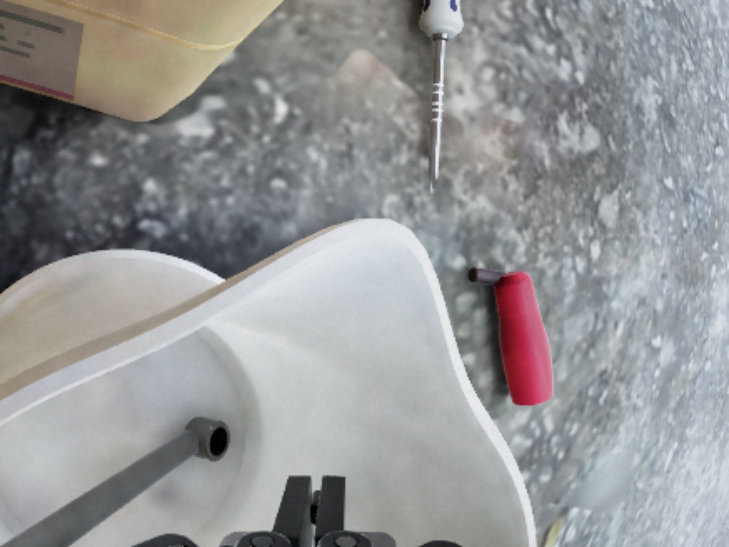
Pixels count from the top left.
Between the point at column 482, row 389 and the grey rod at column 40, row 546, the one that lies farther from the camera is the point at column 482, row 389.
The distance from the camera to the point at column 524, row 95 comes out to 38 centimeters.
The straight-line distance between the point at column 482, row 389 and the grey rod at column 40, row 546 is 31 centimeters.
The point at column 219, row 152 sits 27 centimeters from the camera.
